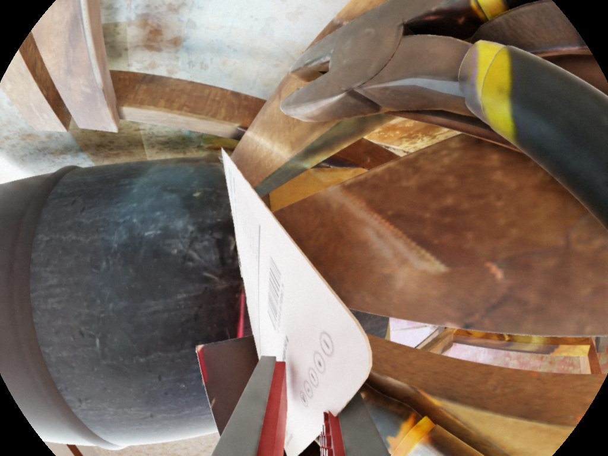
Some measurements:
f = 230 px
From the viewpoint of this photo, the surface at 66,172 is 23.6 cm away.
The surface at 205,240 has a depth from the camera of 25.5 cm.
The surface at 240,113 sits 21.1 cm from the camera.
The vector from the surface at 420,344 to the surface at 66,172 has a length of 84.3 cm.
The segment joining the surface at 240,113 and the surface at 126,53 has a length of 19.1 cm.
